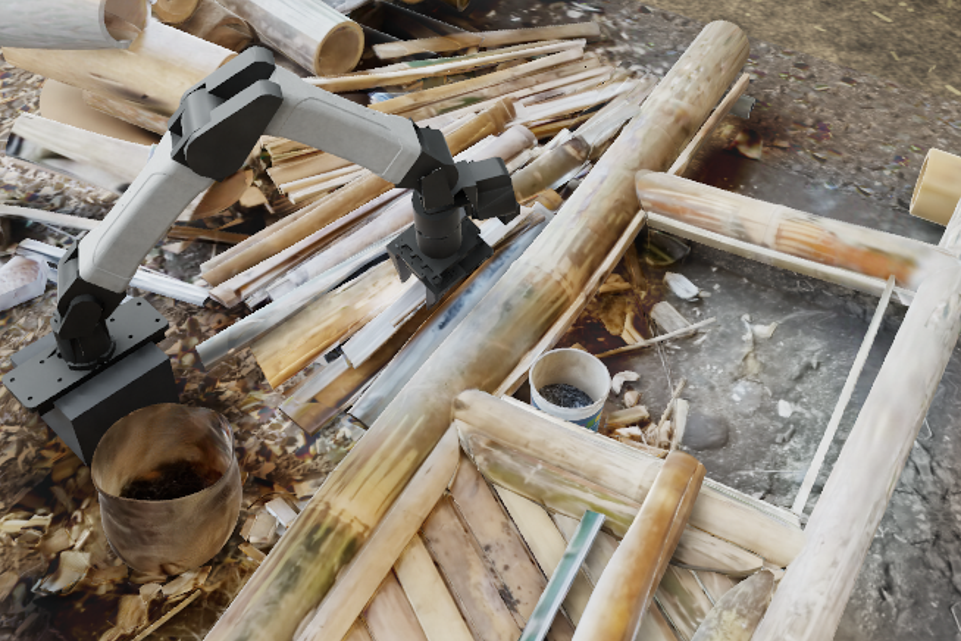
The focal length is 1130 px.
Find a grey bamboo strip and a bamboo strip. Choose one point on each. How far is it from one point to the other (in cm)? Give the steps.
Grey bamboo strip: at (359, 355), depth ≈ 146.4 cm
Bamboo strip: at (228, 294), depth ≈ 152.6 cm
Gap in the image plane ≈ 19.6 cm
Depth gap = 152.6 - 146.4 = 6.2 cm
Distance = √(gap in the image plane² + depth gap²) = √(19.6² + 6.2²) = 20.6 cm
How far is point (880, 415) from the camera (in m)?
1.283
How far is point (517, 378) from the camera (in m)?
1.406
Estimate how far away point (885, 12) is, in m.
2.178
